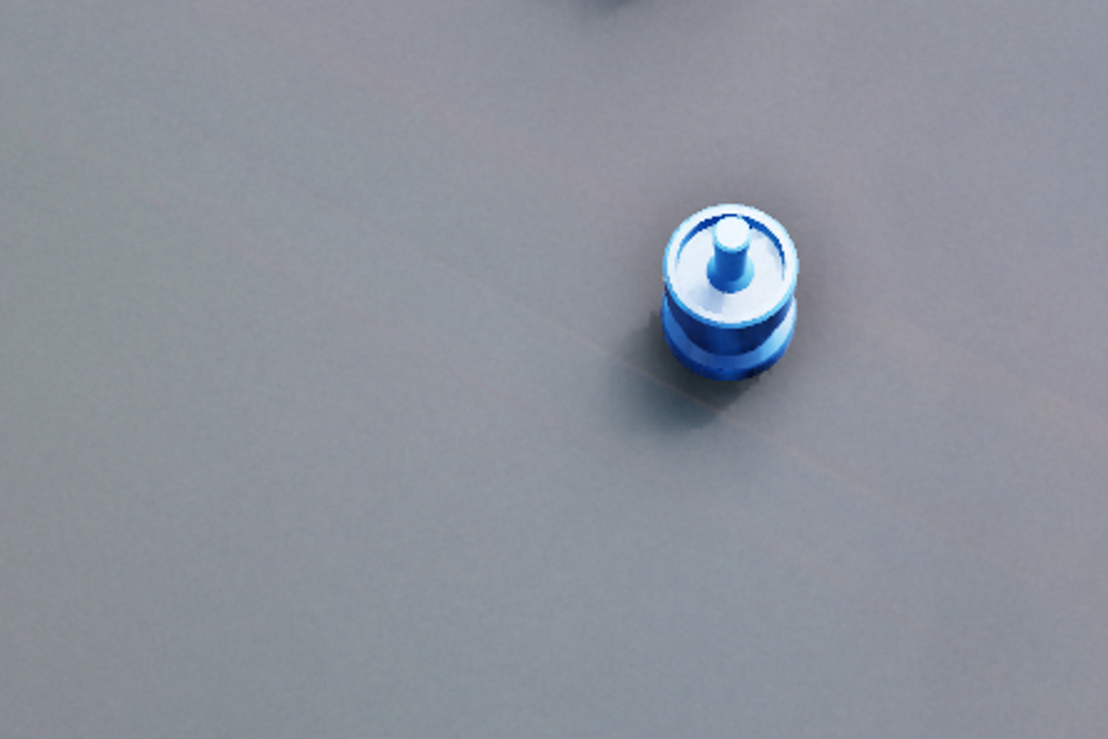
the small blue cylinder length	19 millimetres
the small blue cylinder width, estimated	13 millimetres
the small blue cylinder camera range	140 millimetres
